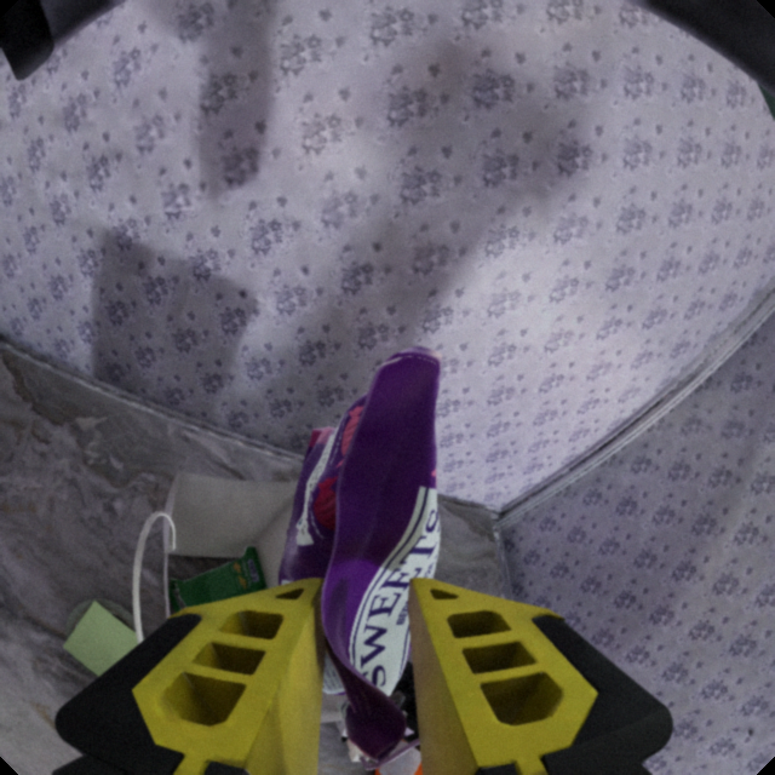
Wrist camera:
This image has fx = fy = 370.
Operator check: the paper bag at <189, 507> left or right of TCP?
Left.
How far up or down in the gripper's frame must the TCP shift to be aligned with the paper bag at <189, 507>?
11.9 cm down.
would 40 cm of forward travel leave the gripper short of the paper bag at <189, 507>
No.
